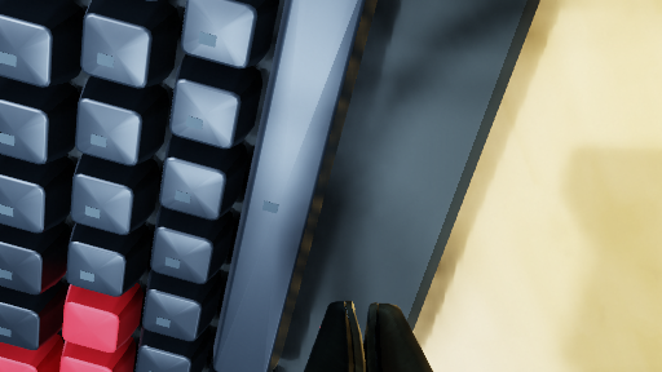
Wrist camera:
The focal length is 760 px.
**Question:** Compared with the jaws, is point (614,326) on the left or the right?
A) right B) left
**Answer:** A) right

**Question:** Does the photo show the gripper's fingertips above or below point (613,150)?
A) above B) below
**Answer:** B) below

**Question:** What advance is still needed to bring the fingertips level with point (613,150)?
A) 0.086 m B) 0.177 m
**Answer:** A) 0.086 m

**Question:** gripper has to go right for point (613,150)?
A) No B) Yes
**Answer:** B) Yes

